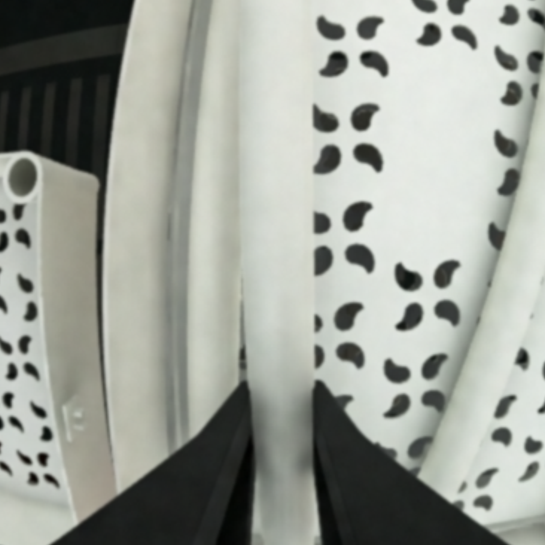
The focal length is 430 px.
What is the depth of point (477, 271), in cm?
14.2
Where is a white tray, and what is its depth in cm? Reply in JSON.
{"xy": [171, 303], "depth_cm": 13.4}
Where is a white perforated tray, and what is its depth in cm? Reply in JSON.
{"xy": [66, 384], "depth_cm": 15.0}
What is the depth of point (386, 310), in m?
0.142
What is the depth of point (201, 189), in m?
0.120
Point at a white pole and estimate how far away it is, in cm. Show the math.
Location: (268, 253)
Edges: (239, 187), (312, 186)
Size in pixels = √((312 − 239)² + (187 − 186)²) = 73 px
Physical size ≈ 1.6 cm
Distance from the camera = focal length × physical size ÷ size in pixels = 430 × 1.6 ÷ 73 = 9.4 cm
